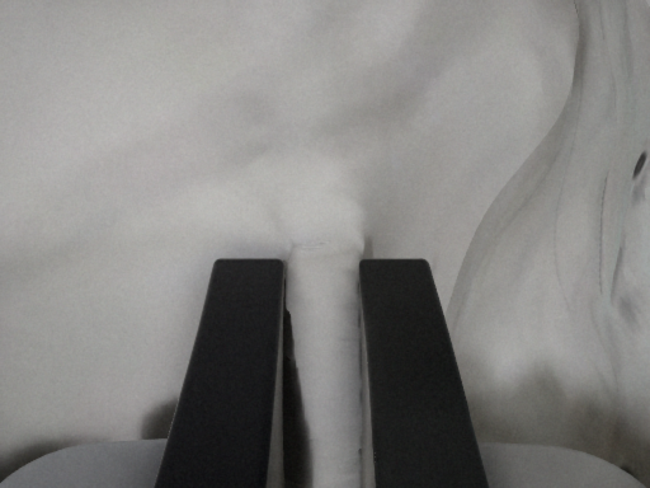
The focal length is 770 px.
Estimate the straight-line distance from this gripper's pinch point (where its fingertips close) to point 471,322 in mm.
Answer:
86

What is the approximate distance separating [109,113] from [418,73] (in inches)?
1.82

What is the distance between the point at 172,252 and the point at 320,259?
0.016m

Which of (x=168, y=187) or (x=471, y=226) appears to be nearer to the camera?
(x=168, y=187)

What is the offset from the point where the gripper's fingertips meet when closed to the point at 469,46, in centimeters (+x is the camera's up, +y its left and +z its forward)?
(4.1, -2.2, 3.3)

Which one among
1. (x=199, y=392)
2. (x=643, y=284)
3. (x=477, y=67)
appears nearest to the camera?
(x=199, y=392)

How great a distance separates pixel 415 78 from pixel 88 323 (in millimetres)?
55

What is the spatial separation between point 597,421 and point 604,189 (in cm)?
6.1

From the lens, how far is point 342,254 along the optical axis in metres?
0.077

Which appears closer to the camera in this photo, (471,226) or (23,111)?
(23,111)

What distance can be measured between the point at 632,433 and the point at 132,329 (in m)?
0.164

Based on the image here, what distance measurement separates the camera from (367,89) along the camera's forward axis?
97 mm

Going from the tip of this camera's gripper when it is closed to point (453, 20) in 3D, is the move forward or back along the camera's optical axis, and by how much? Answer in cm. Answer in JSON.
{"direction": "forward", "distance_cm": 3.1}

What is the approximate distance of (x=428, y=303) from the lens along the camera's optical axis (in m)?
0.069

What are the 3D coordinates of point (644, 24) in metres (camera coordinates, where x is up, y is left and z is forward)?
(0.065, -0.094, 0.226)

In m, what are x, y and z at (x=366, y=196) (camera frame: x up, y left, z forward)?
(0.005, -0.005, 0.087)

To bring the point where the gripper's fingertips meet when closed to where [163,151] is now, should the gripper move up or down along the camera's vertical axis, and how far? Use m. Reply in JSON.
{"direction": "up", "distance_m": 0.020}

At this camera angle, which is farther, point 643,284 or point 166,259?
point 643,284

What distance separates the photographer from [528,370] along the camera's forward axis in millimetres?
176

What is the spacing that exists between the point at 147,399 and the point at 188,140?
28 millimetres

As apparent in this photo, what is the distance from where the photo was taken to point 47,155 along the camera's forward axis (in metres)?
0.075

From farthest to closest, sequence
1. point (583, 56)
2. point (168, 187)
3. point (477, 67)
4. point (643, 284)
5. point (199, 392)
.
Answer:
point (643, 284)
point (583, 56)
point (477, 67)
point (168, 187)
point (199, 392)

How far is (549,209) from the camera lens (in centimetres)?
18.6

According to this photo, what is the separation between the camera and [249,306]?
0.223ft

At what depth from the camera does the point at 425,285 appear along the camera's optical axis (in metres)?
0.072

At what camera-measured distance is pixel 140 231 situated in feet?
0.258

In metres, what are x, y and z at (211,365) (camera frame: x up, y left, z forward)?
(-0.009, 0.009, 0.060)
